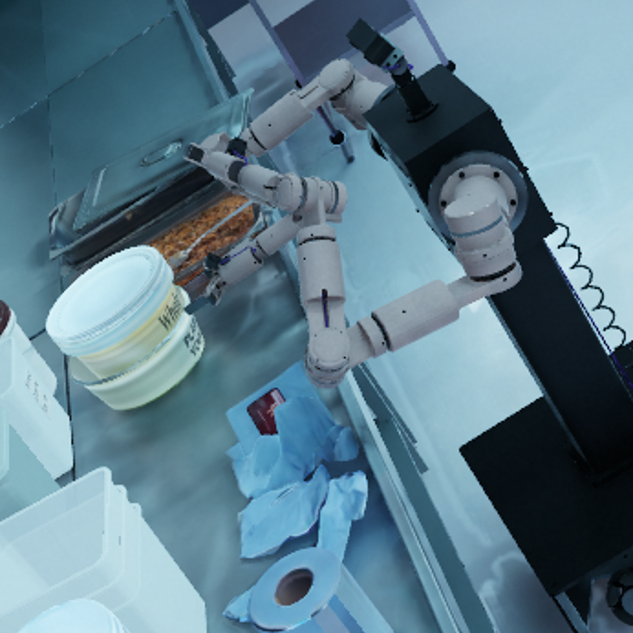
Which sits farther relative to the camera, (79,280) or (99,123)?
(99,123)

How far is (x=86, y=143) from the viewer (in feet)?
14.381

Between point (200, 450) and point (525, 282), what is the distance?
69.5 centimetres

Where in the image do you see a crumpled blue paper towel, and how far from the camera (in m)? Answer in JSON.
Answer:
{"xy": [350, 493], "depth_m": 2.197}

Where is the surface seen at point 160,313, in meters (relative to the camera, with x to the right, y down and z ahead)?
(-0.318, -0.006, 2.807)

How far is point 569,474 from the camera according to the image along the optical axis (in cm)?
295.9

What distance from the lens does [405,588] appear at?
204.1 cm

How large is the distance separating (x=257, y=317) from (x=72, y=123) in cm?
196.5

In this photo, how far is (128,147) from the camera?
4.146m

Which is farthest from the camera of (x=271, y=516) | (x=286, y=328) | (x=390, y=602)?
(x=286, y=328)

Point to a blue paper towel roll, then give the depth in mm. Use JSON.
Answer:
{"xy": [289, 591], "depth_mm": 1936}

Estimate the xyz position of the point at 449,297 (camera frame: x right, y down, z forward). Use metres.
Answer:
(0.205, -0.030, 2.173)

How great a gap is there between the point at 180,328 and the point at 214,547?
0.617 metres

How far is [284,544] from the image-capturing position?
2.267 meters

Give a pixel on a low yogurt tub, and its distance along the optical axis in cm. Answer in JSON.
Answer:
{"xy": [149, 375], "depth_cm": 281.7}

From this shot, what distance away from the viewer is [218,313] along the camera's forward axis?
3014 mm

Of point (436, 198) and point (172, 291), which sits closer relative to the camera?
point (436, 198)

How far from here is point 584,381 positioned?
2786 millimetres

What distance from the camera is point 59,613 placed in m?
1.937

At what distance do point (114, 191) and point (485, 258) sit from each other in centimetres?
158.0

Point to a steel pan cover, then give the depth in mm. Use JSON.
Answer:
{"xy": [154, 171], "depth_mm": 3477}

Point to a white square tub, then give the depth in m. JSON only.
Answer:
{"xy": [44, 564], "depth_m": 2.191}
